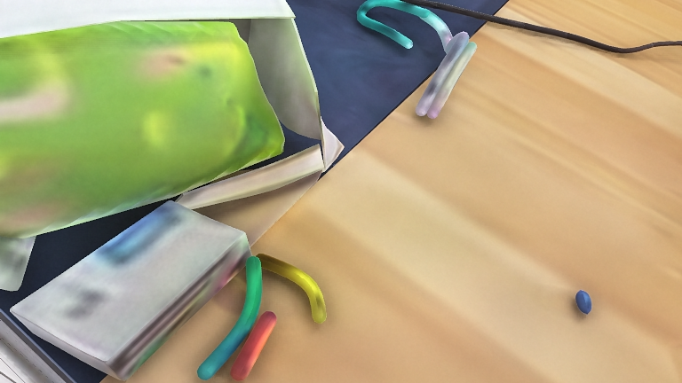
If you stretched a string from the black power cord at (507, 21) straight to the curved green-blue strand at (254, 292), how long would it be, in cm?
29.7
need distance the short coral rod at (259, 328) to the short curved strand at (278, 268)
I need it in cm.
2.9
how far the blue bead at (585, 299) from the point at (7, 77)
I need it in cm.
26.3
